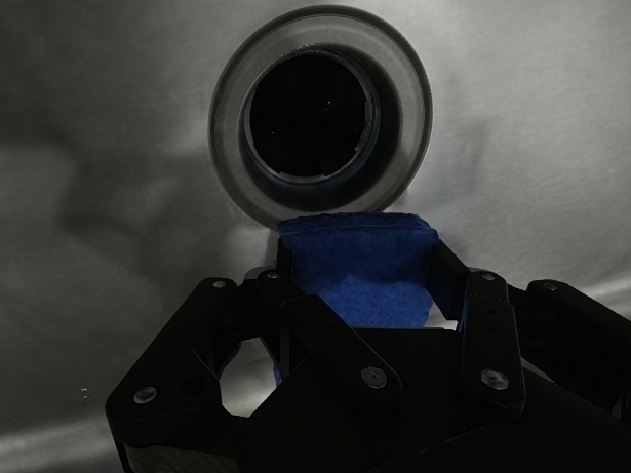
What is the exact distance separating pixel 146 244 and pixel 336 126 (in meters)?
0.15

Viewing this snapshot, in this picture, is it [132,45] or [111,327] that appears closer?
[132,45]

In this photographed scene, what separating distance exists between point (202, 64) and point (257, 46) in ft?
0.09

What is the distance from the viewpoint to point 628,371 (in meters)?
0.09

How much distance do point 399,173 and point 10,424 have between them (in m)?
0.33

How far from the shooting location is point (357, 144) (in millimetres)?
239

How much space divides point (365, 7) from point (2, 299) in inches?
10.05

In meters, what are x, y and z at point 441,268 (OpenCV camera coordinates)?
(0.051, 0.013, 0.147)

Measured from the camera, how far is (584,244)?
24.9 cm

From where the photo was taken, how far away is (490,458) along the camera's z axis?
1.58 inches

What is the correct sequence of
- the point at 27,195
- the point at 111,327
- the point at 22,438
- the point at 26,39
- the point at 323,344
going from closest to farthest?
the point at 323,344 → the point at 26,39 → the point at 27,195 → the point at 111,327 → the point at 22,438

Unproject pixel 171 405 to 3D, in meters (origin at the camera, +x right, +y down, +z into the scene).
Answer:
(-0.031, 0.035, 0.069)

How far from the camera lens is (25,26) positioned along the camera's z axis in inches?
5.15

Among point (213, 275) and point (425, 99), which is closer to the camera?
point (425, 99)

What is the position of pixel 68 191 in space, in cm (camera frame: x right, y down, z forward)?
(-13.1, -2.4, 16.8)

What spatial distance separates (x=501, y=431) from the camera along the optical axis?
0.141ft

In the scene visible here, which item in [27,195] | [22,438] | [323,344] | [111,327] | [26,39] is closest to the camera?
[323,344]

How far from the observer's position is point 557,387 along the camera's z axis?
8.4 cm

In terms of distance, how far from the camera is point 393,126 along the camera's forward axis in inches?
7.96

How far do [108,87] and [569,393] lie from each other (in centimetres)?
19.7

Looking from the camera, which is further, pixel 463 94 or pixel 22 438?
pixel 22 438

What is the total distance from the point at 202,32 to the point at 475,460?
0.17 meters

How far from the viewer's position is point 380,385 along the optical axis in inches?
2.85
